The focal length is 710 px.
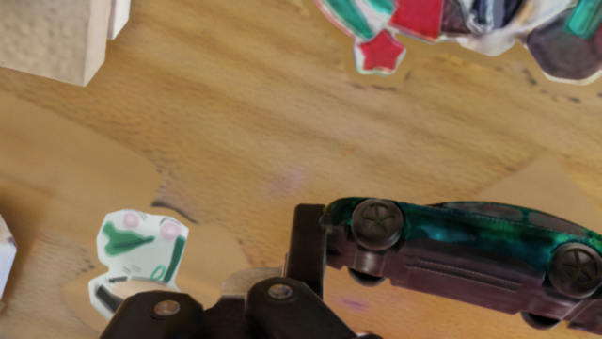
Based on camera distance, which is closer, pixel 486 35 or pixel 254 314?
pixel 254 314

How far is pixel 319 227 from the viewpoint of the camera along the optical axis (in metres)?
0.15

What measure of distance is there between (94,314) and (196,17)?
0.13m

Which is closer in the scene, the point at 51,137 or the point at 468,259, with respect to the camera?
the point at 468,259

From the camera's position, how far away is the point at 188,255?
246mm

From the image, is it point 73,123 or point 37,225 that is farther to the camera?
point 37,225

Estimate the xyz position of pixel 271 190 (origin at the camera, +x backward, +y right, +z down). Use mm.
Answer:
(-228, -10, 7)

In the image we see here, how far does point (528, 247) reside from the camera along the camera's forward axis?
0.14 m

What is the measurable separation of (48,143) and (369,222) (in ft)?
0.41

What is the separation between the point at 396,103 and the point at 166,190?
0.08 m

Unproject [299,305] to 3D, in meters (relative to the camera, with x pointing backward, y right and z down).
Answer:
(-0.115, 0.000, 0.022)

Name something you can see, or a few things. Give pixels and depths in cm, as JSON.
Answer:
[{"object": "toy car", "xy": [441, 240], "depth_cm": 14.5}]

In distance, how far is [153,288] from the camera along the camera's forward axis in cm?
25.6

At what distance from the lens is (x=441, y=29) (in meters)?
0.19

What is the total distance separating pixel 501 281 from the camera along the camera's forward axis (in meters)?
0.15

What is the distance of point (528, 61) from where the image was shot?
7.77 inches

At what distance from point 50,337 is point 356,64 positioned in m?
0.17

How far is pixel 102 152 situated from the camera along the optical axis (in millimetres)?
226
